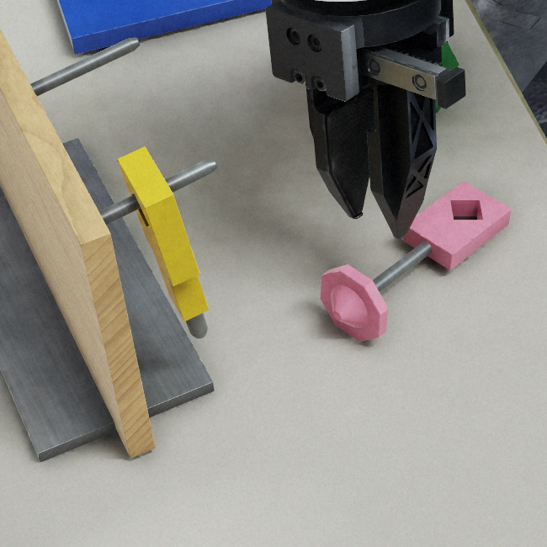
Input: Which is more close to camera, pixel 169,25 or the yellow block near 149,181?
Output: yellow block near 149,181
Input: Which is more close to camera, pixel 218,119 or the board near 95,354?
Output: board near 95,354
Input: Which is more close to camera, pixel 234,149 or pixel 83,324?
Output: pixel 83,324
Input: How far into the scene is pixel 231,246, counting from the camera? Measure in centimetres.
Output: 62.3
Input: Estimate depth: pixel 451,324. Measure in centimetres.
Output: 58.9
Input: Along the viewing direction, how far away is pixel 255,282? Measure in centimetres.
Output: 60.9
